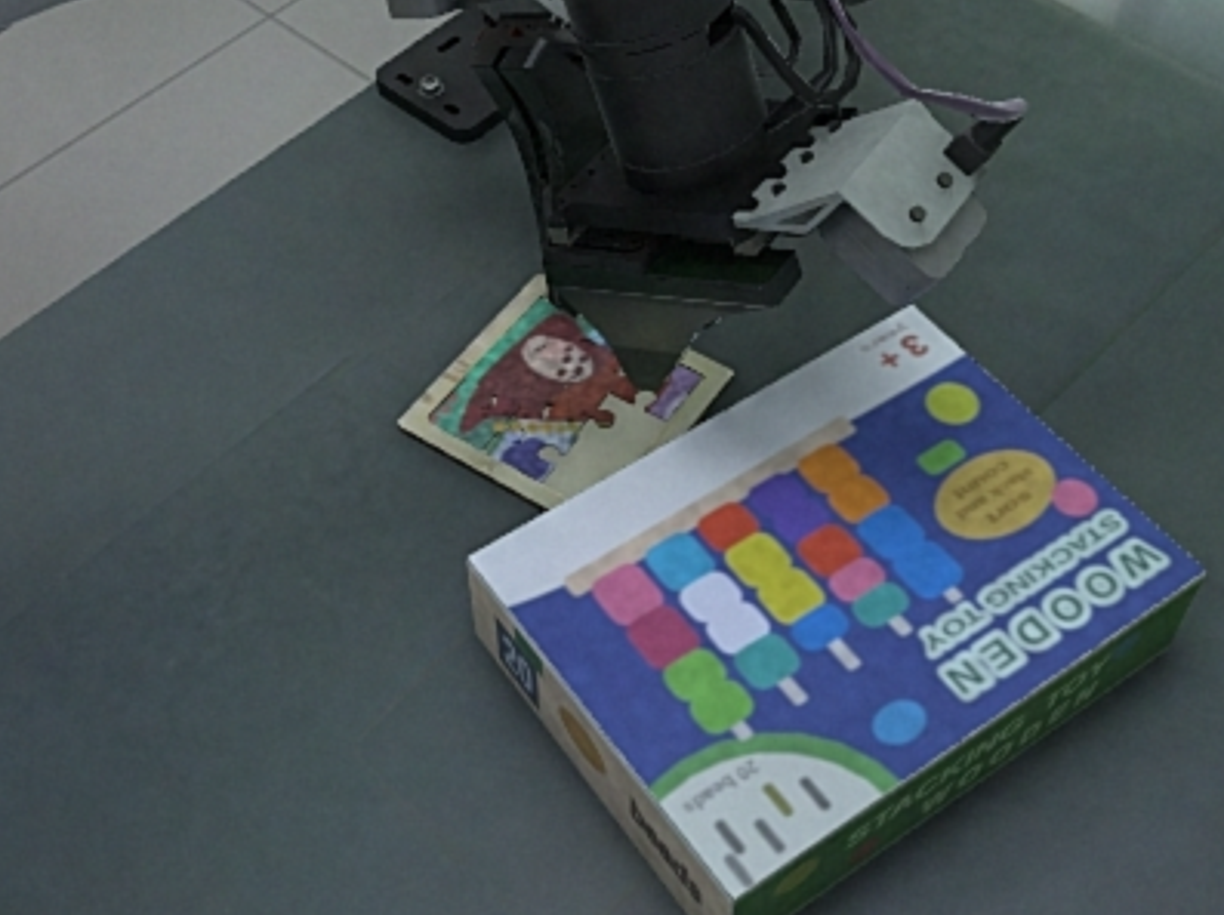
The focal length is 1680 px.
Is the width of the stacking toy box above 30 cm?
nope

